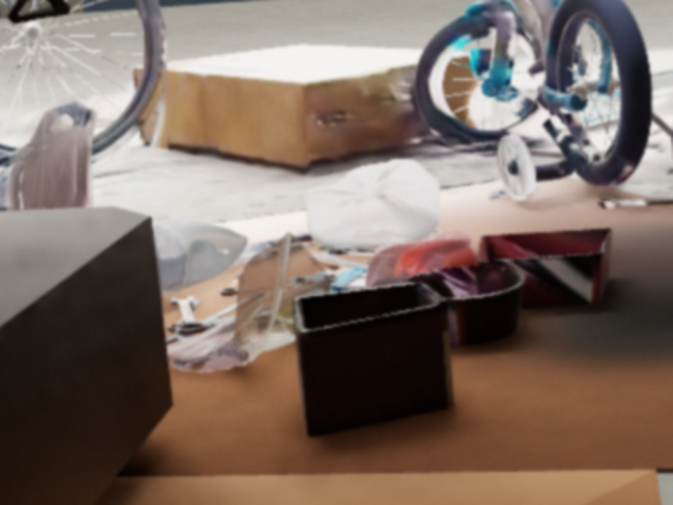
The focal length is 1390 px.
Please report the distance between the lens and the dark red tray at 570,280. Answer: Roughly 6.2 ft.
Please report the distance between the lens and the dark open box at 359,382. Answer: Roughly 4.9 ft.
Please report the distance between the lens and the surface at 209,96. Answer: Roughly 11.0 ft.
Please report the distance between the lens and the small bicycle at 541,0. Answer: Roughly 9.1 ft.
Please report the distance between the lens and the surface at 597,181. Answer: Roughly 8.3 ft.
Please report the distance between the lens and the surface at 116,288. Answer: Roughly 4.4 ft.
What's the z-distance of the surface at 263,84 from the camera? Answer: About 10.3 ft from the camera.
From this vantage point, how far off is the surface at 443,56? Answer: Somewhere near 10.2 ft.
